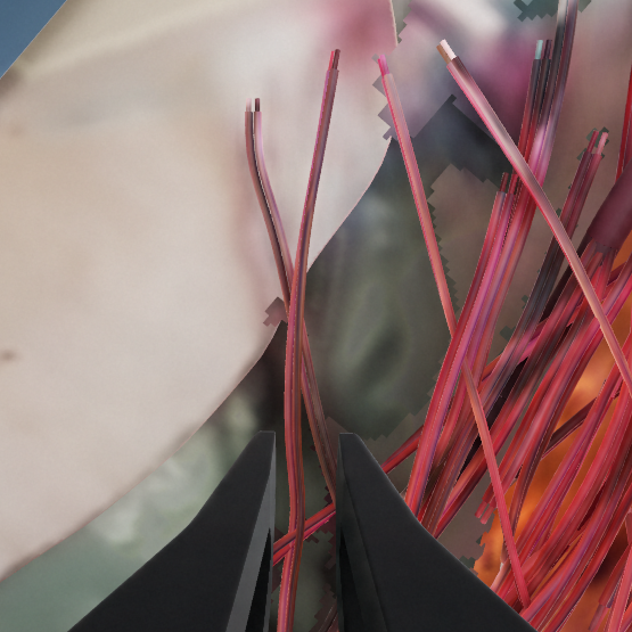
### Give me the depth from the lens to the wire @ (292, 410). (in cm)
13.5

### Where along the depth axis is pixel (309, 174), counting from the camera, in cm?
13.1

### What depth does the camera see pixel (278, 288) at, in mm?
134

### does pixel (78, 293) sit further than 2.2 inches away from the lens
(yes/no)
Yes.

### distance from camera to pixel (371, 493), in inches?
3.6

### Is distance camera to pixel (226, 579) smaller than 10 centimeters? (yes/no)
Yes.

